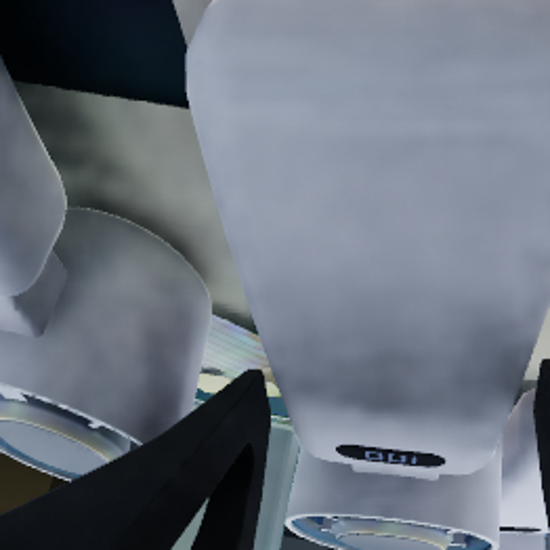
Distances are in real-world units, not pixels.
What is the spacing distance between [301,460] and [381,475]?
1.09 inches

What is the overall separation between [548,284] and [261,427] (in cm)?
6.9

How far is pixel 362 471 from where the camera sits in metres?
0.135

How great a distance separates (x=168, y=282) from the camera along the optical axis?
0.422 ft

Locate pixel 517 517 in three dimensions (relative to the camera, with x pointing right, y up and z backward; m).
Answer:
(0.082, -0.093, -0.194)

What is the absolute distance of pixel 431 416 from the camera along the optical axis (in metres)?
0.091

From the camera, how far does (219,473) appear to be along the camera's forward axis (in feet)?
0.297

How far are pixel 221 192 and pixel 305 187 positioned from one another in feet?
0.033

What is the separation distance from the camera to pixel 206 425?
0.090 m

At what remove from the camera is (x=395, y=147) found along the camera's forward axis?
49 millimetres

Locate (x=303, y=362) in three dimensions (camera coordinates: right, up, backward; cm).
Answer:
(0.4, -1.3, -8.5)

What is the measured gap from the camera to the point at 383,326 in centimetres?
7.2

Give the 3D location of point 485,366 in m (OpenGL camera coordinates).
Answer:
(0.027, -0.013, -0.074)

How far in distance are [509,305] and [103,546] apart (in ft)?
0.171

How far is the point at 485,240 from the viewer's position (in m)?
0.055

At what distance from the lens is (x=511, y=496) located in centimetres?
17.4
